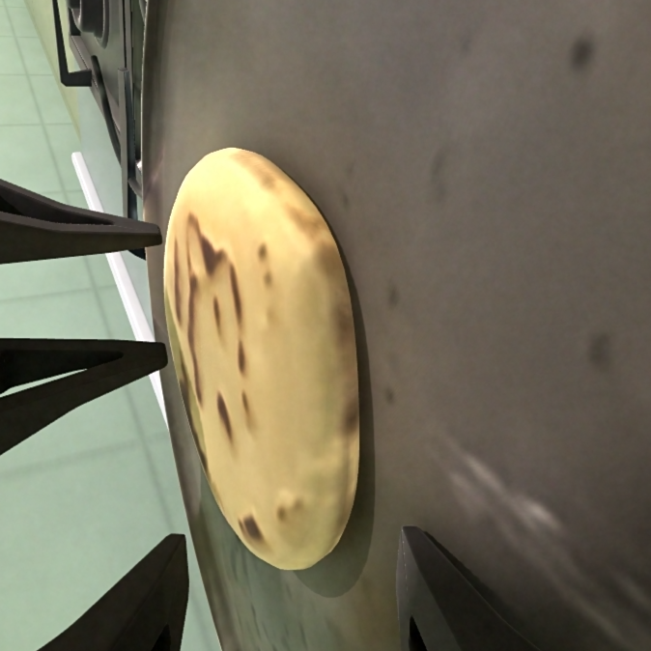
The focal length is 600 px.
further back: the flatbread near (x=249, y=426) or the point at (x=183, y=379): the point at (x=183, y=379)
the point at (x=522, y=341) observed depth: 80 millimetres
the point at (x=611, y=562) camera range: 73 millimetres
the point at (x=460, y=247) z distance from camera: 88 millimetres
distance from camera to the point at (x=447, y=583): 85 millimetres
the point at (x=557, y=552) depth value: 80 millimetres
